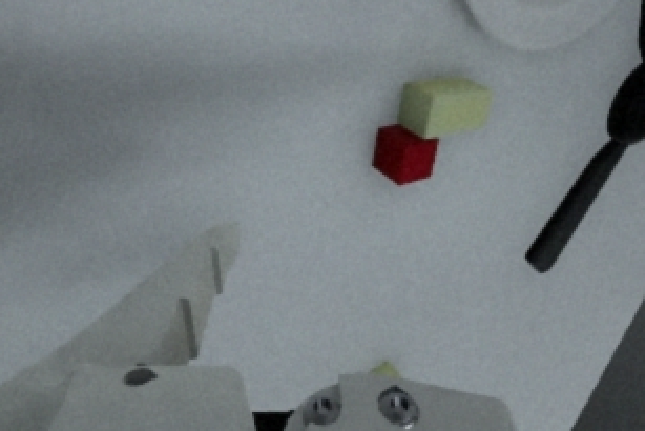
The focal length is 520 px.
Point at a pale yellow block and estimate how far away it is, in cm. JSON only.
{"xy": [465, 97], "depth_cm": 22.9}
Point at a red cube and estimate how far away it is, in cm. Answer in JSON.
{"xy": [419, 160], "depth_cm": 22.9}
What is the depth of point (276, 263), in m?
0.235
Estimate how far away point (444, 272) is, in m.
0.323
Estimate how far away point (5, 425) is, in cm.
7.1
